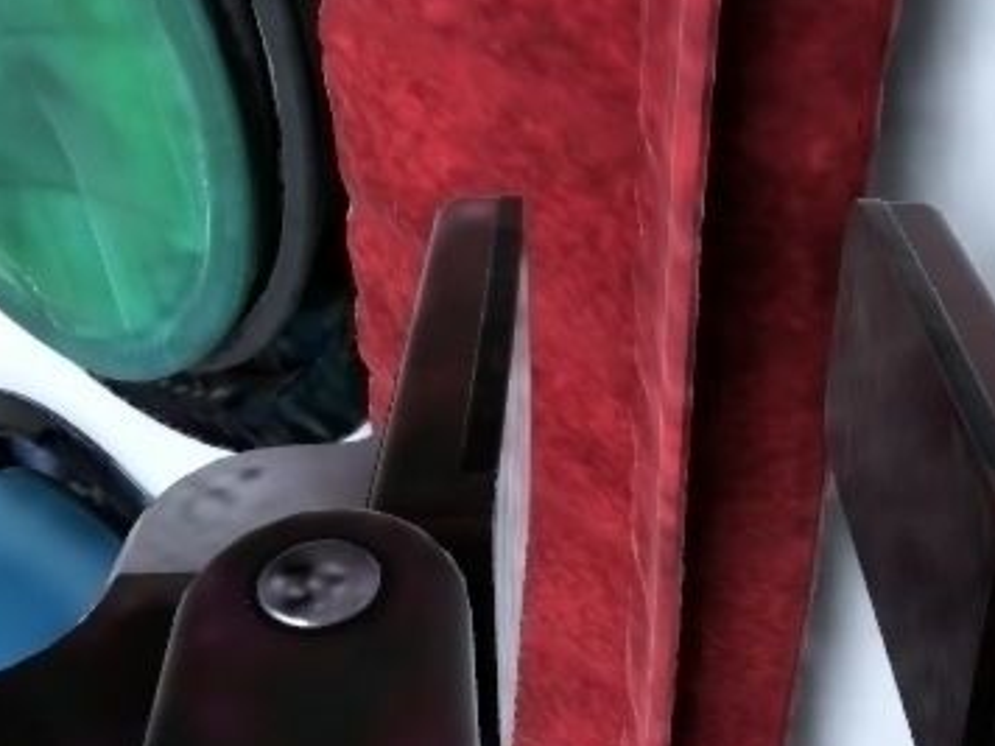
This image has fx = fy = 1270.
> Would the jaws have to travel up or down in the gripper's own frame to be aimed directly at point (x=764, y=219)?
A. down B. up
A
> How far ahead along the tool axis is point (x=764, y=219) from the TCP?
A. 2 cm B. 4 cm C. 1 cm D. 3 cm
B
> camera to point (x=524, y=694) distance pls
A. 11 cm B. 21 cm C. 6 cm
B
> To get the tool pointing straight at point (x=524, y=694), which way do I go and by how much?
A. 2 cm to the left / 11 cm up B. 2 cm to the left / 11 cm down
B
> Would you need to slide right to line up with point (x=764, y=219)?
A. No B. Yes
B
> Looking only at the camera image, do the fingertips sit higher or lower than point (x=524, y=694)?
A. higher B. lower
A
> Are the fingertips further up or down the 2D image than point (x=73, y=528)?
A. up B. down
A
